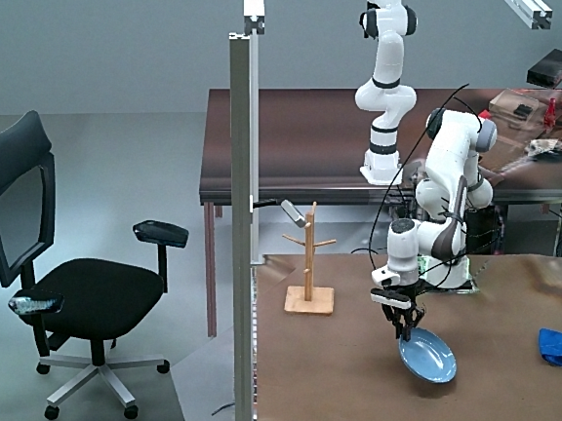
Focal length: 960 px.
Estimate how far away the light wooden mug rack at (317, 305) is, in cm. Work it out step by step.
True span ≈ 35.4 cm
Edge pixels: (305, 314), (310, 211)
Span in pixels = √((310 − 305)² + (314 − 211)²) = 103 px
Distance from the camera = focal length × true span ÷ span in pixels = 960 × 35.4 ÷ 103 = 329.9 cm
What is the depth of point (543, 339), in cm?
304.0
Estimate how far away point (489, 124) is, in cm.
290.6
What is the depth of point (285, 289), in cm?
331.9
